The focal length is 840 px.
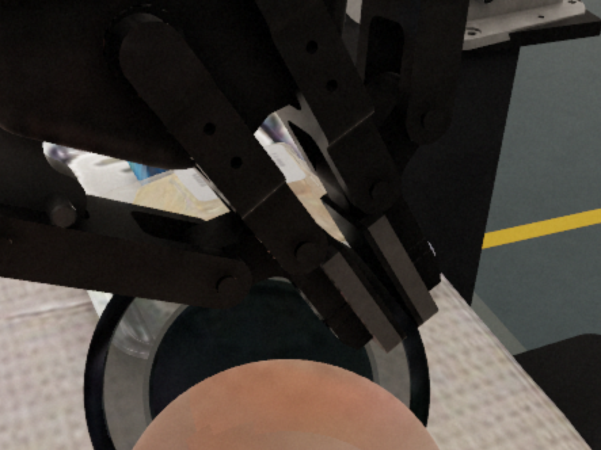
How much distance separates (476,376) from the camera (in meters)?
0.42

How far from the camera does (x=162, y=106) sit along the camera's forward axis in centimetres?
15.0

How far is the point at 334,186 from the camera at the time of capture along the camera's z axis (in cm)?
19.3

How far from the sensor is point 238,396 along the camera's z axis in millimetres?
136

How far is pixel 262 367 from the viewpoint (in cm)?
14.3

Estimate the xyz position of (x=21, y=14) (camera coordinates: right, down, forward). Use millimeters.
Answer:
(-47, -35, 143)

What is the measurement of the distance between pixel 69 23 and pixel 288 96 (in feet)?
0.15

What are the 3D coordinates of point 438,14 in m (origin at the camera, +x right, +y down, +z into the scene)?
(0.028, -0.043, 0.176)

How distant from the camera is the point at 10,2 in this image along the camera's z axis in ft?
0.46

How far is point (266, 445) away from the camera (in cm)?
12.8

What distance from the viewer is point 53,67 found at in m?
0.15

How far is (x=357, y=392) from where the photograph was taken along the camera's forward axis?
13.9 cm

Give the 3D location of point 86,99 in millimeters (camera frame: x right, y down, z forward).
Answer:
(-39, -22, 153)
